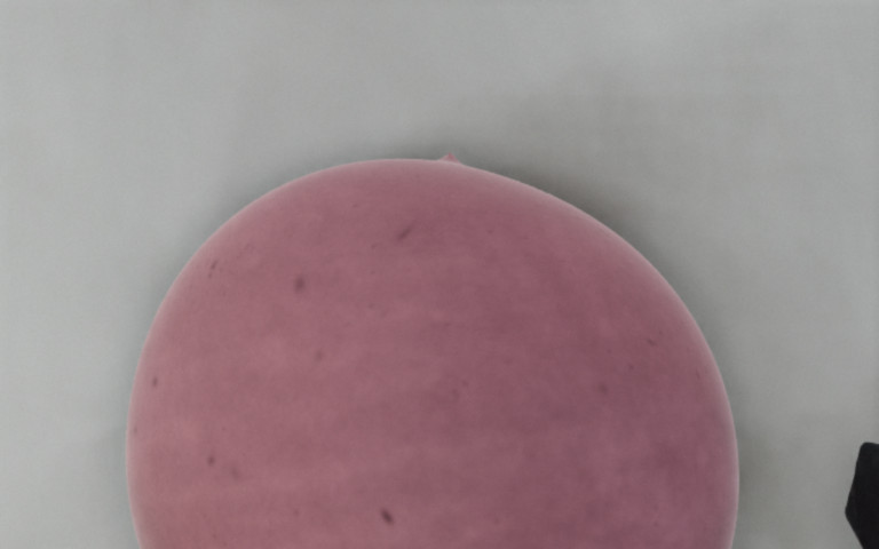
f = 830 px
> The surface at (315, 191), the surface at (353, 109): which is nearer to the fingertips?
the surface at (315, 191)
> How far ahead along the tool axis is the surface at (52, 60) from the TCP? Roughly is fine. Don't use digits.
six centimetres
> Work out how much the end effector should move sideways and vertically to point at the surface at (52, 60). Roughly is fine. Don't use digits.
six centimetres left; three centimetres up
